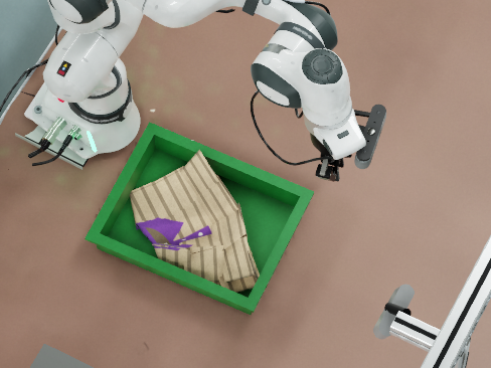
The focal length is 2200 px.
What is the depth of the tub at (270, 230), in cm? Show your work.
Physical size ≈ 37.3 cm
Edges: (116, 181), (283, 253)
Size in the image = √((283 - 116)² + (253 - 181)²) = 182 px
Distance from the camera = focal length · physical size / size in the image = 2200 · 37.3 / 182 = 450.9 cm
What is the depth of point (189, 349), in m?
4.384
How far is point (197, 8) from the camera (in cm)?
384.0
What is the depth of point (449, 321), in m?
3.172
